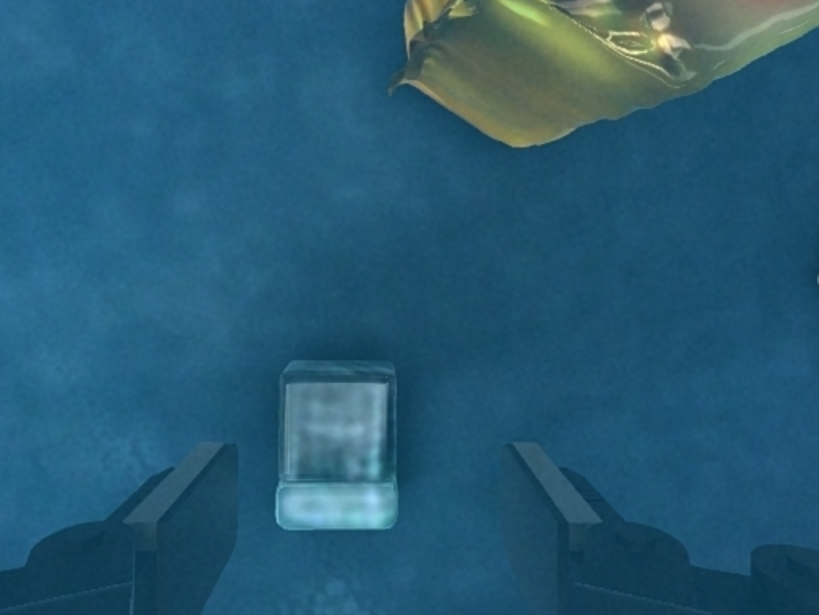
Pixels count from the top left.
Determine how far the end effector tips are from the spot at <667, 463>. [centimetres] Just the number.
8.4

